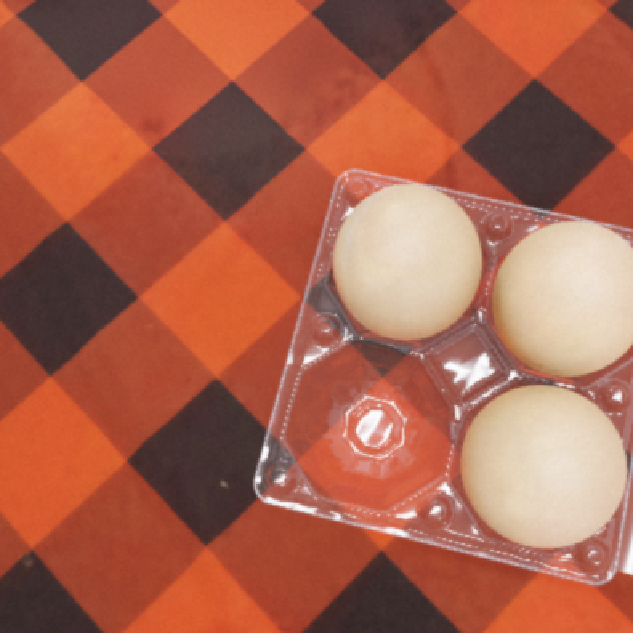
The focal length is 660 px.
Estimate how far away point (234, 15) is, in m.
0.26
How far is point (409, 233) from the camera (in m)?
0.17
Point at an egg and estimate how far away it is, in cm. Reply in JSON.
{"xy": [547, 286], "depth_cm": 16.7}
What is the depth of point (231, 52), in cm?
25.3
